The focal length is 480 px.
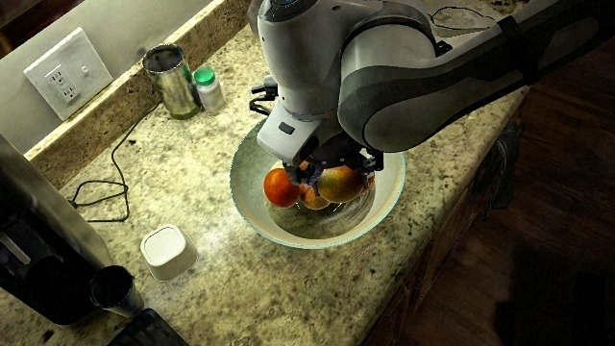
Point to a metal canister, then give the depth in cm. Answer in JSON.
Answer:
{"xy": [173, 86], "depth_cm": 94.2}

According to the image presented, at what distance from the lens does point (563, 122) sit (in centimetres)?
205.8

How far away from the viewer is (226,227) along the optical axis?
87.4 cm

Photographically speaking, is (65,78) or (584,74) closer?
(65,78)

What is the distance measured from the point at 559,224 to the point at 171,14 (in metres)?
1.545

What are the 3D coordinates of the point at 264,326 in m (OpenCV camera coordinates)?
(-0.068, 0.243, 0.767)

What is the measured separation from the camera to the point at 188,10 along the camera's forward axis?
40.81 inches

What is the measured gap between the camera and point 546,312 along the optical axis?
1626 mm

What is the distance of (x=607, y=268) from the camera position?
1.692 meters

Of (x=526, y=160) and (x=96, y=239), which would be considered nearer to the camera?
(x=96, y=239)

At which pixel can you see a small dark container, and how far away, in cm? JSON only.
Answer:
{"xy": [104, 294], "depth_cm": 76.5}

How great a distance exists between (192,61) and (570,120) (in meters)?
1.684

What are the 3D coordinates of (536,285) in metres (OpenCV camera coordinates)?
(0.795, 0.392, 1.680)

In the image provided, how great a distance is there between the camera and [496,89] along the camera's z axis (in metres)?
0.424

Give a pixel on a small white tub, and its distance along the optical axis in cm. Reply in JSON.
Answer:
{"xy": [160, 244], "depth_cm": 81.3}

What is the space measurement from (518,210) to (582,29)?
1.594m

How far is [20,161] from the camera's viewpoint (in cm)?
63.5

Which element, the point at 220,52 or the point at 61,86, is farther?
the point at 220,52

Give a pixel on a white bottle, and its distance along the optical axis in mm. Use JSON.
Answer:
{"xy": [208, 97], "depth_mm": 996}

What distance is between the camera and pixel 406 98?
0.420 metres

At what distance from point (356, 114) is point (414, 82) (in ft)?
0.193

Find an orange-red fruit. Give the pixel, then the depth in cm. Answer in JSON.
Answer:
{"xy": [278, 188], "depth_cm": 81.1}
